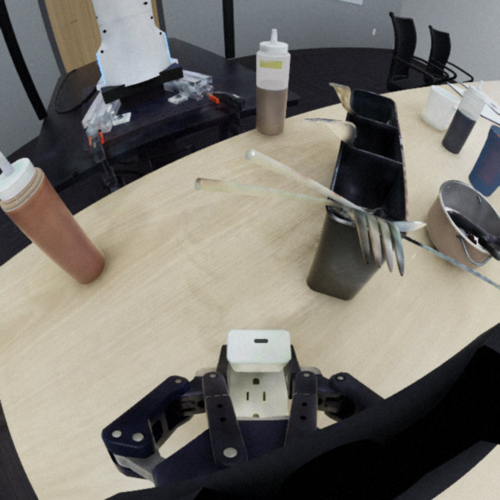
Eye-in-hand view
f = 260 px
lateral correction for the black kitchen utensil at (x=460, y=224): right
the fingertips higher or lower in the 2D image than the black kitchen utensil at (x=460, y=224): lower
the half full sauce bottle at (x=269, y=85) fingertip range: 34.4 cm
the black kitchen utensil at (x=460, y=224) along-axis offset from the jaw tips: 10.4 cm
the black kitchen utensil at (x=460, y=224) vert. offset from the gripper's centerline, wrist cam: up: 9.7 cm
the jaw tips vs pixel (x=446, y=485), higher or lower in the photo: higher
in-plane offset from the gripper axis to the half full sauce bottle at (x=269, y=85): right: 2.2 cm, up: 29.0 cm
